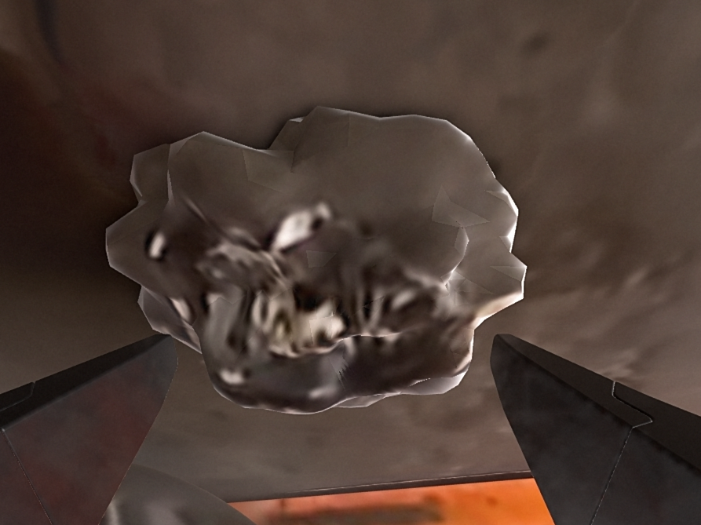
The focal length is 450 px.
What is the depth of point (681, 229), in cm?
13.5
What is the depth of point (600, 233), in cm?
13.6
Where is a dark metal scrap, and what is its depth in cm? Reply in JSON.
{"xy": [338, 225], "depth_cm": 10.8}
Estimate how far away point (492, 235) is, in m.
0.12
